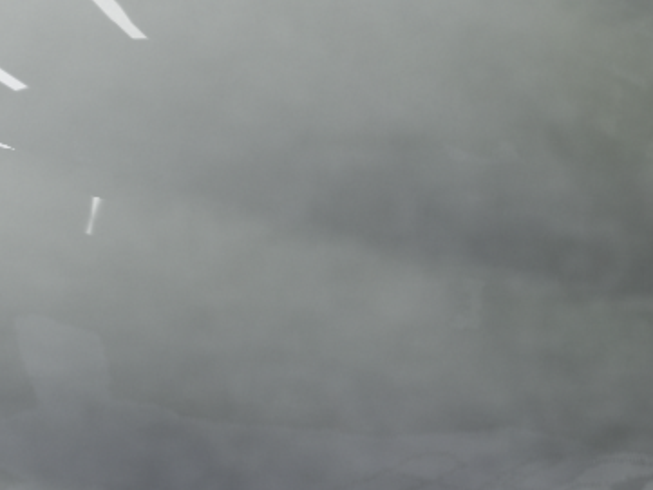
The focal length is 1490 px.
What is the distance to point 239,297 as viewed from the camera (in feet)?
0.211

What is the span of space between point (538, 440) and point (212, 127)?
21 mm

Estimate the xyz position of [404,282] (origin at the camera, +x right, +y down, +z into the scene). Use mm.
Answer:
(3, 2, 65)

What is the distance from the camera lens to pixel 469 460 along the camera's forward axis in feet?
0.223

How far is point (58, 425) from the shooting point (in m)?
0.067

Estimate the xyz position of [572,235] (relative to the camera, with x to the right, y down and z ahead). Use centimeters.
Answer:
(1.1, 0.0, 6.6)

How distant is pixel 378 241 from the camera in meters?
0.065

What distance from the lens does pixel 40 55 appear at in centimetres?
6.3

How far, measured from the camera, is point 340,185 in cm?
6.4

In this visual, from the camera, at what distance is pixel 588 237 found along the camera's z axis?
66 millimetres

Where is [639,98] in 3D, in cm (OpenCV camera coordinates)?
(1.4, -0.7, 6.6)

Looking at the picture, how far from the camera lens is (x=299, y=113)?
0.063m

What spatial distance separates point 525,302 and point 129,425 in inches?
0.72

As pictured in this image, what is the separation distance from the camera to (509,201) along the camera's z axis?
6.5cm

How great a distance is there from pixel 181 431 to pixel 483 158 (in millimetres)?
18
